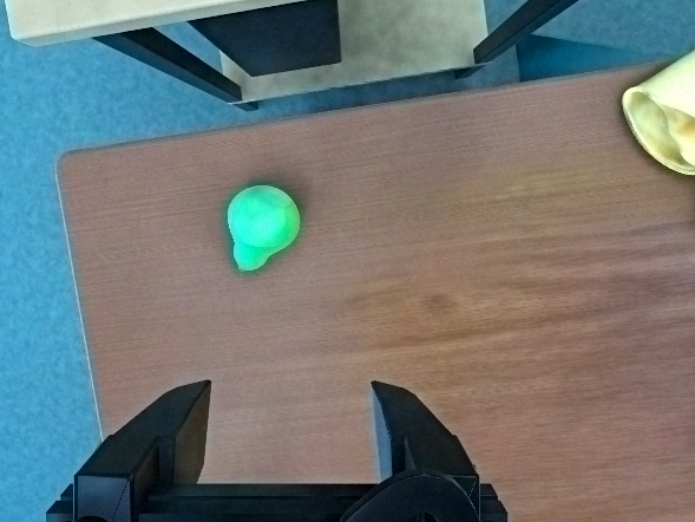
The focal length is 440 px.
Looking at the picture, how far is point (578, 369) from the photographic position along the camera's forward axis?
29.5 cm

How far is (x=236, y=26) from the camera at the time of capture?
1.555ft

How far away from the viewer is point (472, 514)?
96 mm

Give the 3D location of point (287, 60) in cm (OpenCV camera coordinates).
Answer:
(-10.1, -32.9, 67.2)

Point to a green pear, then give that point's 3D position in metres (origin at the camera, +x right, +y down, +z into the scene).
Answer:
[262,228], at (-0.046, -0.019, 0.233)

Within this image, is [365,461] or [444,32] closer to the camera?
[365,461]

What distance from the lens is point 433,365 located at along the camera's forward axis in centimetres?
29.5

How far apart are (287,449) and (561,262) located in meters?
0.208

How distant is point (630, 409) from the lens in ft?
0.988

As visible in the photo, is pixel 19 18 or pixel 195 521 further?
pixel 19 18

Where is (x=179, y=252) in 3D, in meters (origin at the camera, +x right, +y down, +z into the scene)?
(-0.108, -0.008, 0.278)

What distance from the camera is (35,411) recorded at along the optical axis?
3.517 feet

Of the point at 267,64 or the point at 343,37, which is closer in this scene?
the point at 267,64

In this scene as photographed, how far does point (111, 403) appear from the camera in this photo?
0.302 metres

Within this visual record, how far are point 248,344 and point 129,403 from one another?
0.296ft

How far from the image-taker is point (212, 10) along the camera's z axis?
0.889ft

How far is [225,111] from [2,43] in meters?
0.530

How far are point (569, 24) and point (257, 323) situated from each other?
0.937m
